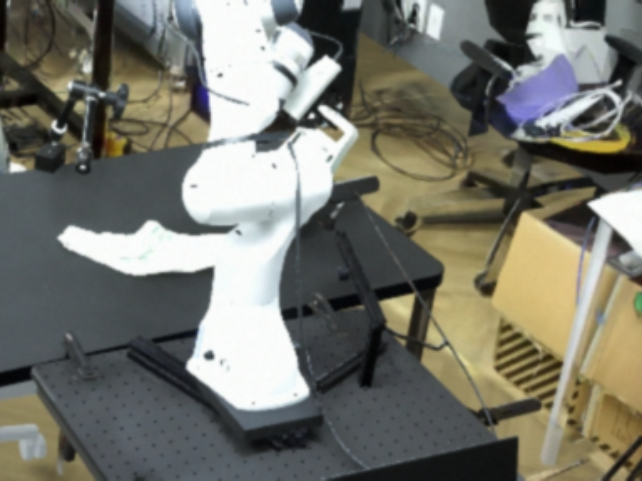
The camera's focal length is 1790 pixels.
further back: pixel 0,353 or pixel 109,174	pixel 109,174
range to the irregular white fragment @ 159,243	349cm
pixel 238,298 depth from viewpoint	294cm
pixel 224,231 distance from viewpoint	362cm
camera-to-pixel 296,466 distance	290cm
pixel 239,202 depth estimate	283cm
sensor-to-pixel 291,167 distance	288cm
